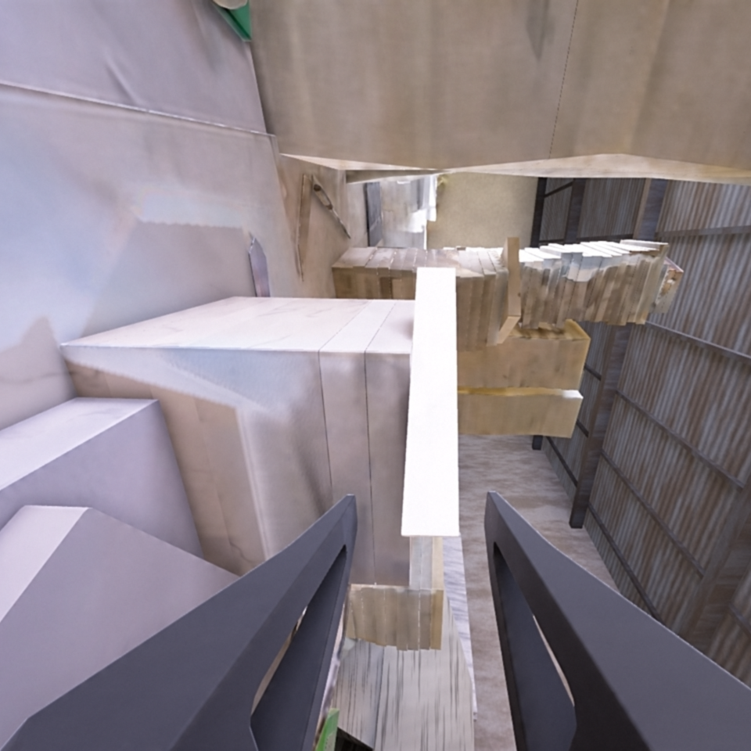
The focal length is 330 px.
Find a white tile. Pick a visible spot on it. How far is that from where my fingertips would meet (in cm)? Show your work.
Where the fingertips would meet: pixel (420, 509), depth ≈ 11.0 cm
White tile: pixel (433, 462), depth ≈ 9.4 cm
Forward = object depth - fingertip depth = 9.4 - 11.0 = -1.6 cm
Right of the fingertips ≈ 0.4 cm
Down from the fingertips ≈ -1.9 cm
Total distance = √(forward² + right² + down²) = √((-1.6)² + 0.4² + (-1.9)²) = 2.5 cm
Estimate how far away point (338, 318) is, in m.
0.147
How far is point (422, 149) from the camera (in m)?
0.254
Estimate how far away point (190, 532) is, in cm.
12.8
